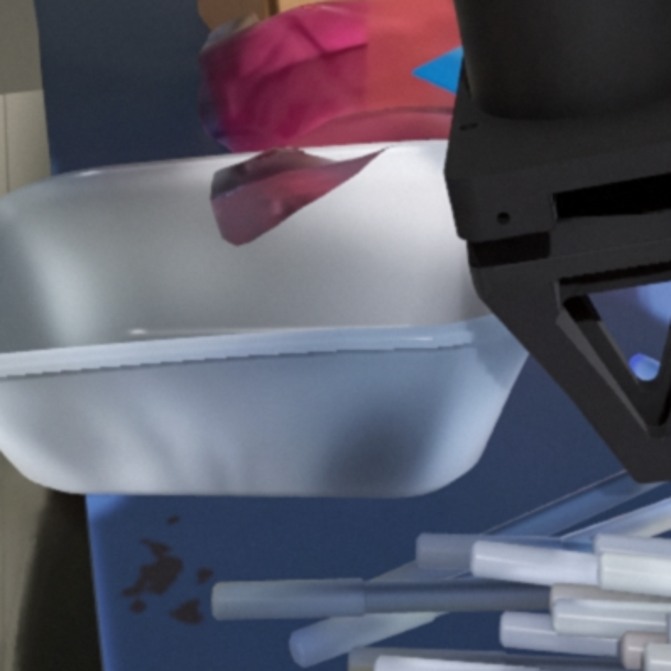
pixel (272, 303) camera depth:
48.5 cm
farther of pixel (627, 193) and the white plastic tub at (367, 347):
the white plastic tub at (367, 347)
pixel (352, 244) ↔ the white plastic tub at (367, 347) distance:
14.7 cm
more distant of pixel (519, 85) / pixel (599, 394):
pixel (599, 394)
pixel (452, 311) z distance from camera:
47.3 cm
